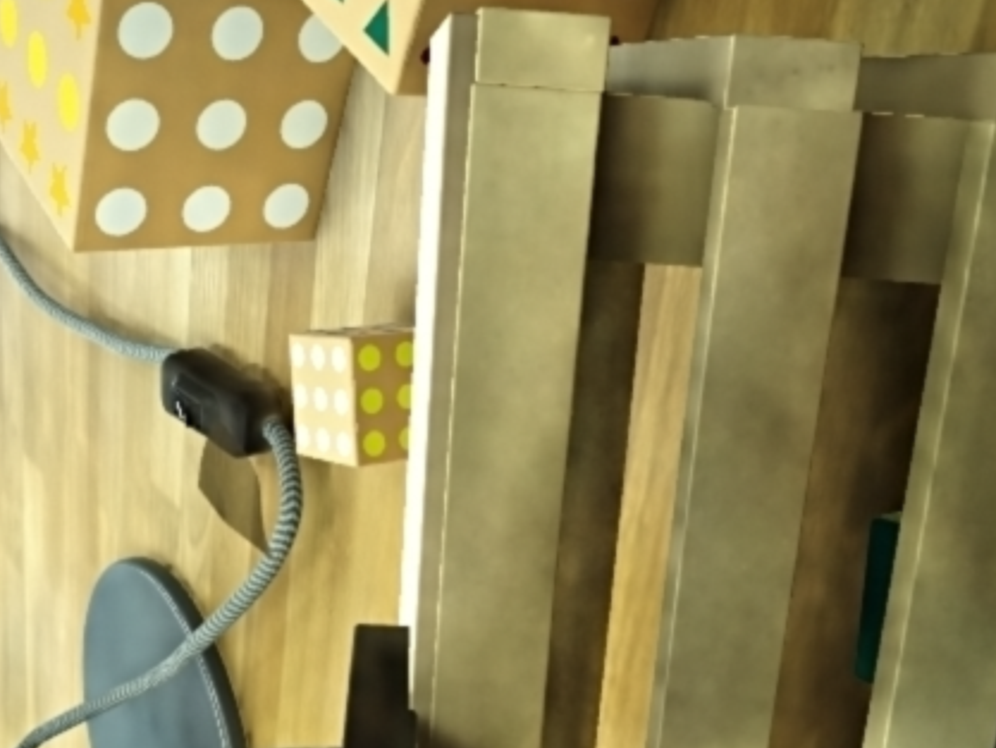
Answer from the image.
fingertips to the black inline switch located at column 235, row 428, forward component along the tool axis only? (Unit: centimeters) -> Estimated 24.1 cm.
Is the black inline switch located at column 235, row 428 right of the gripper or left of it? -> Looks like left.
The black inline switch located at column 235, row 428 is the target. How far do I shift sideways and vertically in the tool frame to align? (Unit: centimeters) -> It's 8.4 cm left and 3.7 cm down.
